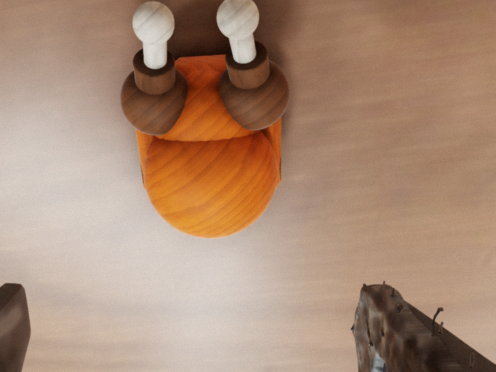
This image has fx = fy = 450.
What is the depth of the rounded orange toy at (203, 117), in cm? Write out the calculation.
Physical span ≈ 4.3 cm
Edges: (130, 123), (283, 112)
Apparent span = √((283 - 130)² + (123 - 112)²) = 153 px
Distance = focal length · physical span / apparent span = 450 · 4.3 / 153 = 12.6 cm
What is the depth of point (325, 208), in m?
0.174
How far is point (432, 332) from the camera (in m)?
0.067
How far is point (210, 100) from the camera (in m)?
0.123
